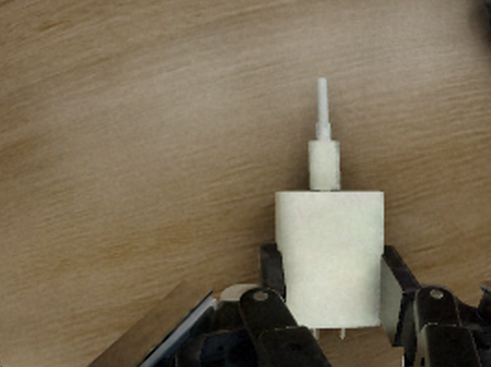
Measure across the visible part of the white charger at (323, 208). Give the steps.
Physical size ≈ 3.8 cm
Endpoints: (275, 208), (383, 208)
Size in the image = 383 - 275 = 108 px
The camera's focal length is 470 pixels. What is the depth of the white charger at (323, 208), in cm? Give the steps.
Depth = focal length × physical size / size in the image = 470 × 3.8 / 108 = 16.5 cm
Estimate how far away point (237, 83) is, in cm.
18.2
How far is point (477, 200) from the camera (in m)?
0.182
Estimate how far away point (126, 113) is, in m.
0.184
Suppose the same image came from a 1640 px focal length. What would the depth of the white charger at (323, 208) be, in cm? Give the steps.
Depth = focal length × physical size / size in the image = 1640 × 3.8 / 108 = 57.7 cm
